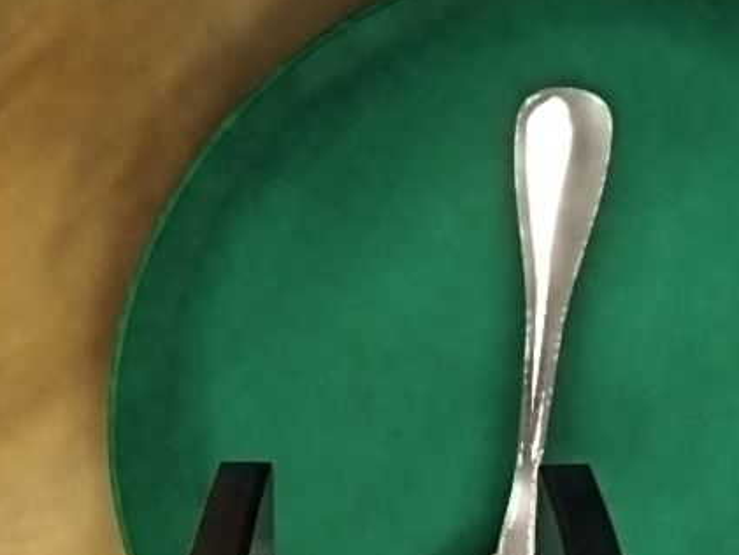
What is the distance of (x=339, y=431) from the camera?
0.242 metres

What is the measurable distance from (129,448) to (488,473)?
72 mm

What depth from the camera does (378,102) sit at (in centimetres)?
22.5

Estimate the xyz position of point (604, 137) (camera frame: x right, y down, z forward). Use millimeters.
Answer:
(44, -26, 222)

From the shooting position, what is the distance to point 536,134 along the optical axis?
0.222 m

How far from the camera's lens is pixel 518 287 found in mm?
233

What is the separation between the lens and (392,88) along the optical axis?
0.735 feet

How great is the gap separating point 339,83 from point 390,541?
3.71 inches

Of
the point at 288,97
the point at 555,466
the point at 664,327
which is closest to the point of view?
the point at 555,466

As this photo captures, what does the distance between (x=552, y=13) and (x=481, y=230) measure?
0.043m

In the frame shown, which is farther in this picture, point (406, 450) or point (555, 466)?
point (406, 450)

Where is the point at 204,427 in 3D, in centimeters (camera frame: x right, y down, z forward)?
(-3.3, 3.0, 24.2)

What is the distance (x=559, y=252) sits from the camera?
0.225 meters

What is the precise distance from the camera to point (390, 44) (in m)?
0.219

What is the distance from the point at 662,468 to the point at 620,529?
0.62 inches

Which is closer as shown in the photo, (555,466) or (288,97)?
(555,466)

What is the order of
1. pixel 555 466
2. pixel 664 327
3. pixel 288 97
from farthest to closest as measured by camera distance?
pixel 664 327 > pixel 288 97 > pixel 555 466

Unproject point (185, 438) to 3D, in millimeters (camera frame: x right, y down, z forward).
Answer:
(-37, 32, 242)

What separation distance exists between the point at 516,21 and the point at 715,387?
82mm

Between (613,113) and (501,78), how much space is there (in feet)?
0.073

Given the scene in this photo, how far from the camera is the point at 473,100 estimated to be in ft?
0.736

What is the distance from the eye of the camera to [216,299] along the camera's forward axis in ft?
0.772
